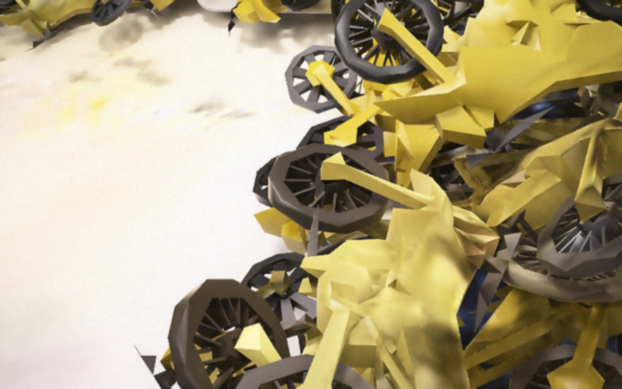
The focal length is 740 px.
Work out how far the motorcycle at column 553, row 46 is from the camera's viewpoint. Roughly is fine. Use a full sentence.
The picture puts the motorcycle at column 553, row 46 at a depth of 25 cm.

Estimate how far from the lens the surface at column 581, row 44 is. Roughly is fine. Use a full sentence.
From the viewpoint of this photo, the surface at column 581, row 44 is 24 cm away.

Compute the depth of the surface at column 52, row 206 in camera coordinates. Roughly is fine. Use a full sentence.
The surface at column 52, row 206 appears at a camera distance of 43 cm.

